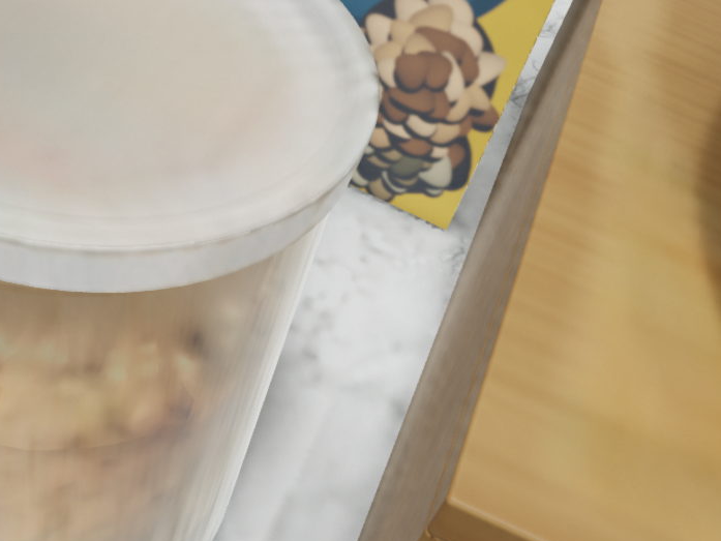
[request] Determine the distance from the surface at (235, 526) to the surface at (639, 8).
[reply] 178 mm
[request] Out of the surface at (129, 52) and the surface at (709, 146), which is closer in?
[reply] the surface at (129, 52)
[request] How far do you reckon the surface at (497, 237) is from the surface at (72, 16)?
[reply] 121 mm
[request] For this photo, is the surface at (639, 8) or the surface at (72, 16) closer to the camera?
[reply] the surface at (72, 16)
